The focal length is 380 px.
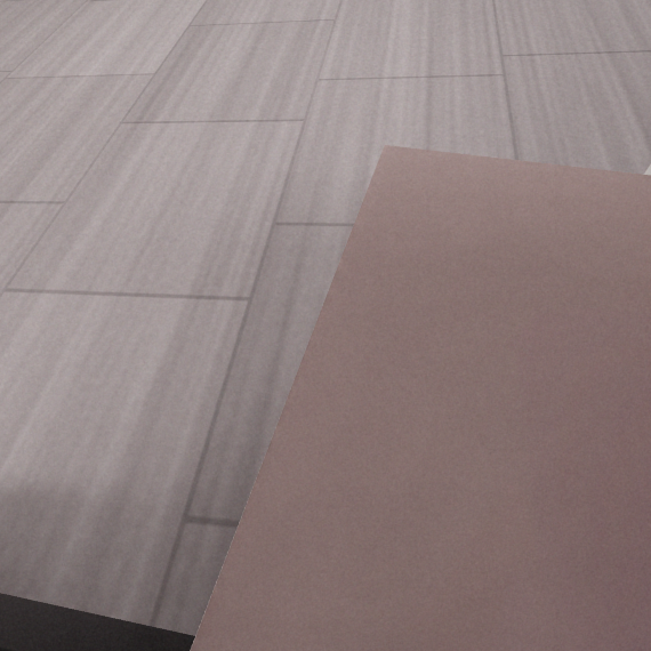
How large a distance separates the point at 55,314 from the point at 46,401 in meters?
0.166

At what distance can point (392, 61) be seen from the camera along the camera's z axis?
3.008 feet

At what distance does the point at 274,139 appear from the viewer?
879 mm

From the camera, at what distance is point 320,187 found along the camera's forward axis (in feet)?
2.582

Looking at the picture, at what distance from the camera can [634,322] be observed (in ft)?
0.473

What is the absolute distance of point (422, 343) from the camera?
0.542 feet

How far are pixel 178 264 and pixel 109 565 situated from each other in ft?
1.514

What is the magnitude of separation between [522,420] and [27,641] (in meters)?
0.516

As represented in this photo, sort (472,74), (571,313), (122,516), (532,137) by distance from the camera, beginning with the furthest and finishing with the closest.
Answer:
(472,74) → (532,137) → (122,516) → (571,313)

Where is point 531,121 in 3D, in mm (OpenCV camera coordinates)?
(483, -481, 729)

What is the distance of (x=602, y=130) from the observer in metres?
0.675

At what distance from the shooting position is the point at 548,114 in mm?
725

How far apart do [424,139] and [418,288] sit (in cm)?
75.8

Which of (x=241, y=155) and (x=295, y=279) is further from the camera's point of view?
(x=241, y=155)

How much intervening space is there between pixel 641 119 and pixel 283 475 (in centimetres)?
102.3

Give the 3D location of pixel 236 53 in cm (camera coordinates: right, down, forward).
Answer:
(-25.1, -84.7, 107.4)

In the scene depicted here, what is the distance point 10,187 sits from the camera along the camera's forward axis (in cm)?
99.4

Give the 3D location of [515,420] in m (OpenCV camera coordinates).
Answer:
(0.077, 0.033, 0.145)

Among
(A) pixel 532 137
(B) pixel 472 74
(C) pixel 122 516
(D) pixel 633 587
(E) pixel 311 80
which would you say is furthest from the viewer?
(E) pixel 311 80

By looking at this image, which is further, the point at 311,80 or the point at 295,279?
the point at 311,80

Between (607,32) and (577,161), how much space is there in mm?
539

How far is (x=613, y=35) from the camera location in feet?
2.552
